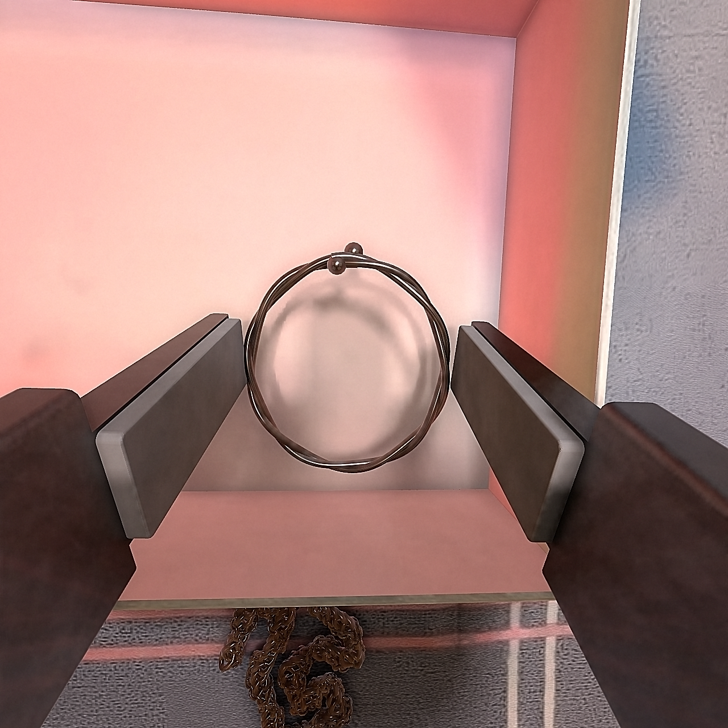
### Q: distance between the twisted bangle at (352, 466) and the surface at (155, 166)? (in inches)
4

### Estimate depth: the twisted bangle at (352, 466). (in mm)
96

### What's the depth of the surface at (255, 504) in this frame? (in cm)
11

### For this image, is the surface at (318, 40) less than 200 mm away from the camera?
yes

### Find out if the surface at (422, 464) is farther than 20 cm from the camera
no

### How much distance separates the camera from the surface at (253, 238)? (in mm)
111

